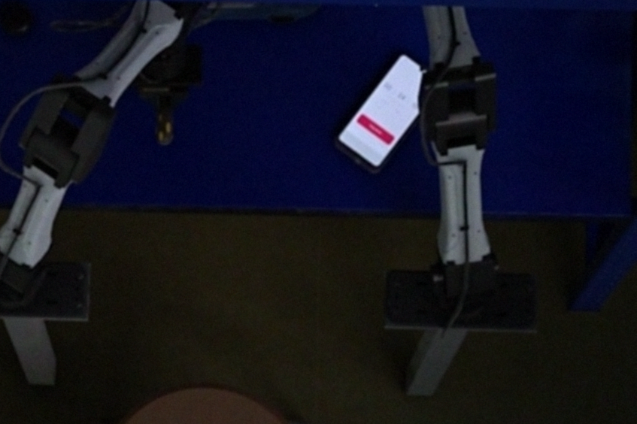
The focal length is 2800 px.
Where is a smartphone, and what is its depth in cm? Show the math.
Location: (364, 140)
Edge pixels: (353, 159), (424, 66)
Apparent size = √((424 - 353)² + (159 - 66)²) = 117 px
Physical size ≈ 16.8 cm
Depth = focal length × physical size / apparent size = 2800 × 16.8 / 117 = 402.1 cm
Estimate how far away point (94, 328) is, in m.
4.628
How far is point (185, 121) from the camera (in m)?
3.939
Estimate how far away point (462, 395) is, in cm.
459.4
